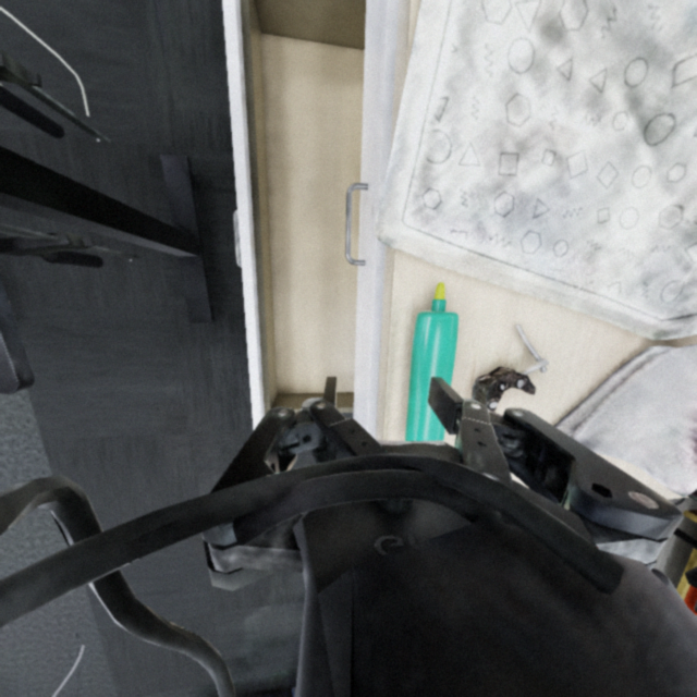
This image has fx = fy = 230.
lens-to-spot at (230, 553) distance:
6.3 centimetres
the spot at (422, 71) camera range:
20.1 centimetres
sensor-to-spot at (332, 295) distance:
52.3 centimetres
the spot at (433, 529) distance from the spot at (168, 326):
126.6 centimetres
